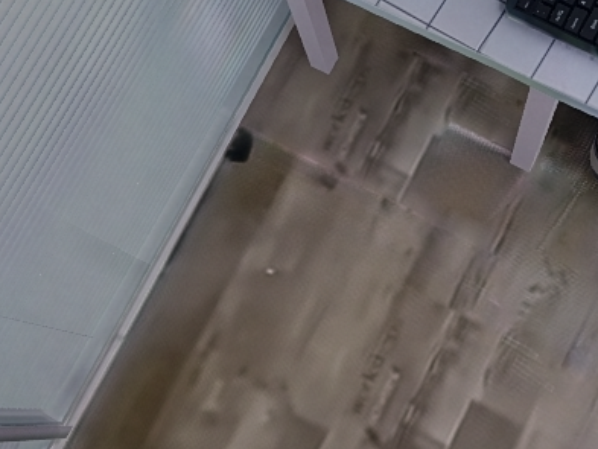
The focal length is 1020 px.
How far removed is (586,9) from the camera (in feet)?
3.832

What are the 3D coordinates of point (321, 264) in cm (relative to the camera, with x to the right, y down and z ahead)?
(4.3, 7.4, 194.3)

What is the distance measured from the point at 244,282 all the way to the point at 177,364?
7.75 inches

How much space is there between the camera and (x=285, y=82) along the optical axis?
2016 millimetres

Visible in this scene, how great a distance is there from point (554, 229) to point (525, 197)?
7.8 cm

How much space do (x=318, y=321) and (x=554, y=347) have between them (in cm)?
42.7

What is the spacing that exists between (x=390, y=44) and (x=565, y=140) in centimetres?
38.4

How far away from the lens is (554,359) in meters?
1.858

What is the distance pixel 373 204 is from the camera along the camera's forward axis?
195.0 centimetres

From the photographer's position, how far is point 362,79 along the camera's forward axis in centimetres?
199.6

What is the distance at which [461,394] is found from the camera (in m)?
1.869

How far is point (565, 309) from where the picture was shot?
6.138 ft

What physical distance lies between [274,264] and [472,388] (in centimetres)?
42.7

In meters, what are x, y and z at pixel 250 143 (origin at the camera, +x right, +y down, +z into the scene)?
(-0.095, -0.158, 2.003)

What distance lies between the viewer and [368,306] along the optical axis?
6.291 feet

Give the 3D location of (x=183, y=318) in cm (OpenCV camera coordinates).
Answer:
(-21.9, 17.8, 195.9)

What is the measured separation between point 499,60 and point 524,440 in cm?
88.1

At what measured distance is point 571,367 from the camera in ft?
6.077
